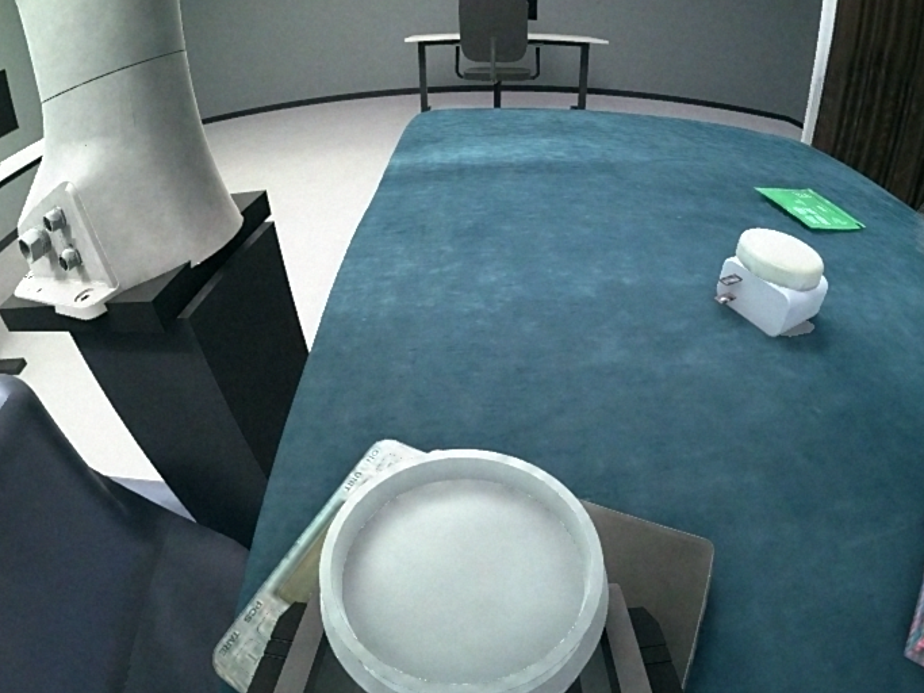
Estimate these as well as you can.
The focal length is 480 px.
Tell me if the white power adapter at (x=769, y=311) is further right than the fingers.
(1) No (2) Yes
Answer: (2) Yes
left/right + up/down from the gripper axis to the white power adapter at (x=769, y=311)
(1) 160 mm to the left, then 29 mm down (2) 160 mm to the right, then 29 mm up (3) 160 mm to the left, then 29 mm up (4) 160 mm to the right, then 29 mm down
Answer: (2) 160 mm to the right, then 29 mm up
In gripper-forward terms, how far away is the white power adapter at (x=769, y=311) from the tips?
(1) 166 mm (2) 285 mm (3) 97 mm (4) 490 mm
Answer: (1) 166 mm
